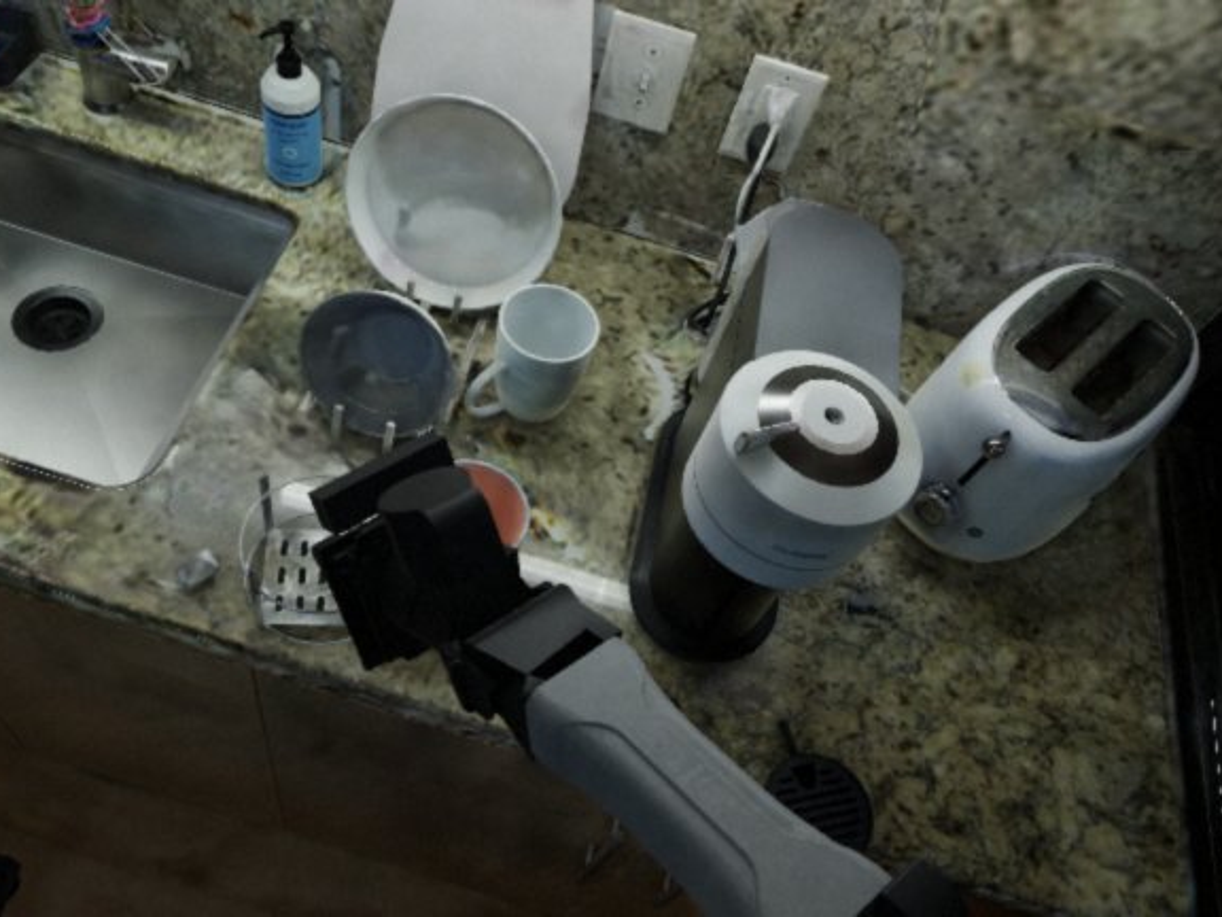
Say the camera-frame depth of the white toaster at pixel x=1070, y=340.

101 cm.

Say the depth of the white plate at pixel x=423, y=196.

101 cm.

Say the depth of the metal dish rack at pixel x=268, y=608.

84 cm.

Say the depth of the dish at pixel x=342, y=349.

94 cm.

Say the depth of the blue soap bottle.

103 cm.

